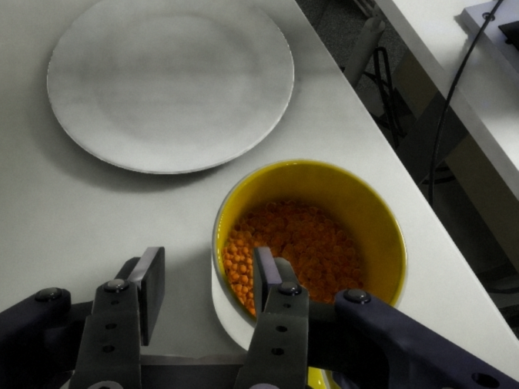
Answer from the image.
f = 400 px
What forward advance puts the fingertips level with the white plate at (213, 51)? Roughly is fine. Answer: 19 centimetres.
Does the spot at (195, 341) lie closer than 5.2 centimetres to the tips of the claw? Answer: Nope.
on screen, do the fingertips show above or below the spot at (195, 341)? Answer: Above.
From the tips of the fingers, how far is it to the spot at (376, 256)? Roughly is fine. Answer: 8 centimetres.
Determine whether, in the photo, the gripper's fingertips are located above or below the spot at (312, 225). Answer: Below.
